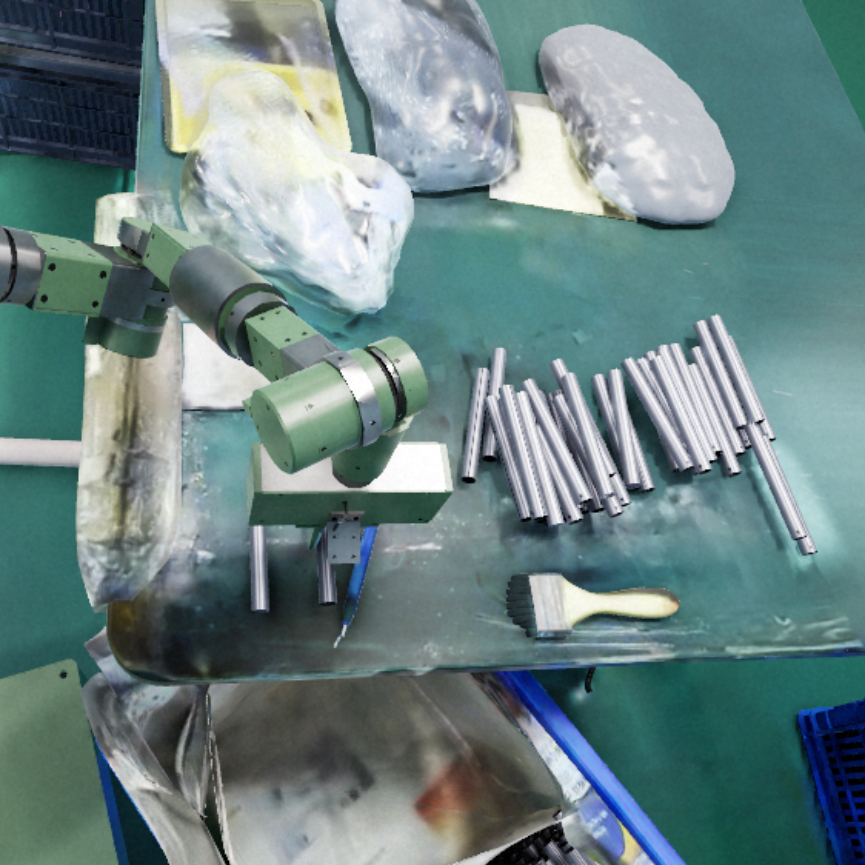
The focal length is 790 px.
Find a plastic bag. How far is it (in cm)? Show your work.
Location: (254, 143)
Opposite edges: (200, 134), (399, 256)
Apparent span = sqrt((399 - 200)^2 + (256 - 134)^2) = 233 px
True span: about 25.7 cm
Distance = focal length * true span / apparent span = 790 * 25.7 / 233 = 87.1 cm
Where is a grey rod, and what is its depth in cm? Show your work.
Location: (550, 490)
Opposite edges: (522, 391), (556, 526)
Apparent span = sqrt((556 - 522)^2 + (526 - 391)^2) = 139 px
True span: about 14.2 cm
Distance = focal length * true span / apparent span = 790 * 14.2 / 139 = 80.7 cm
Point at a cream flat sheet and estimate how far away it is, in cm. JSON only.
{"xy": [536, 174], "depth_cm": 104.6}
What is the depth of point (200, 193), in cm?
85.6
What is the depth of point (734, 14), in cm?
129.8
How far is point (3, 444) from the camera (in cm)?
153.9
